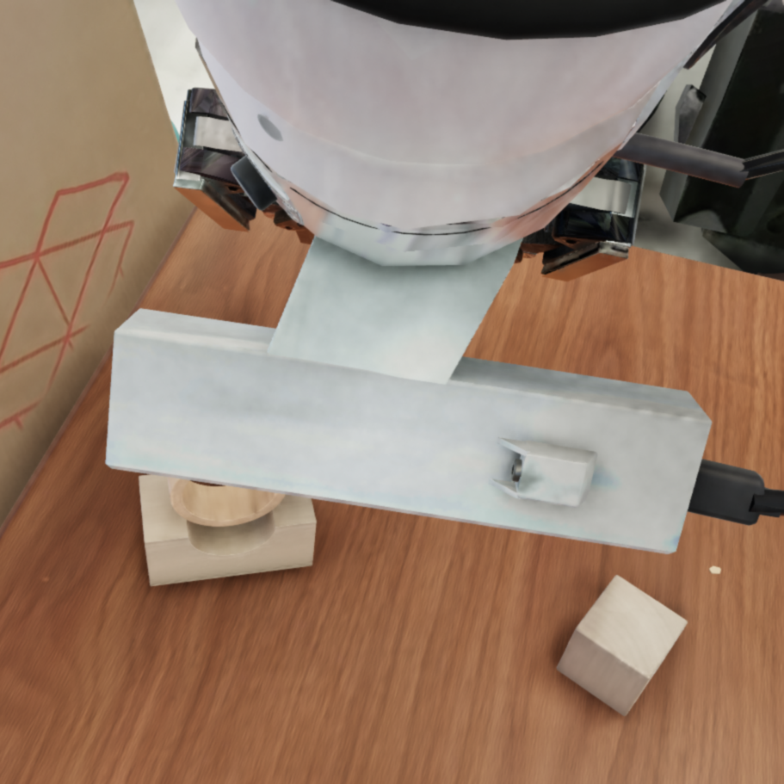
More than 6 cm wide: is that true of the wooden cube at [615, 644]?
no
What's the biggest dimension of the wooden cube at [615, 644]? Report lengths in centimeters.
4.0
